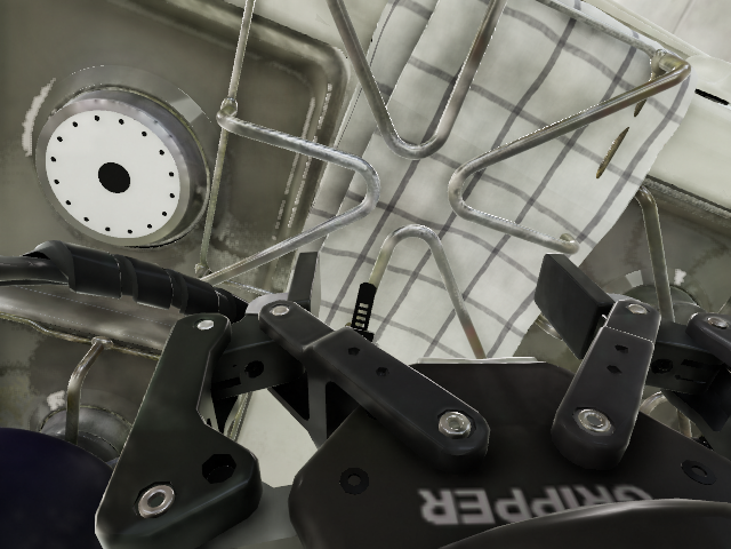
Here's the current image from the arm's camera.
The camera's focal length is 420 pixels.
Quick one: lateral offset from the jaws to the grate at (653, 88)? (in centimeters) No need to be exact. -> right 11 cm
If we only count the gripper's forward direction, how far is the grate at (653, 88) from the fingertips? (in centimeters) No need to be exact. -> 5 cm
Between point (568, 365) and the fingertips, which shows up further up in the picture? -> the fingertips
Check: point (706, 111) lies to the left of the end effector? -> no
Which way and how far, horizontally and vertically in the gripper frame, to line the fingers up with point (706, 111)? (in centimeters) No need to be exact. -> right 18 cm and up 4 cm
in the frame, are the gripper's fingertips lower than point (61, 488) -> no
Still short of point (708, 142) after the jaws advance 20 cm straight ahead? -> no
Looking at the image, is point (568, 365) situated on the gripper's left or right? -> right
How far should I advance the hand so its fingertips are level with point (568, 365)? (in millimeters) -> 113 mm
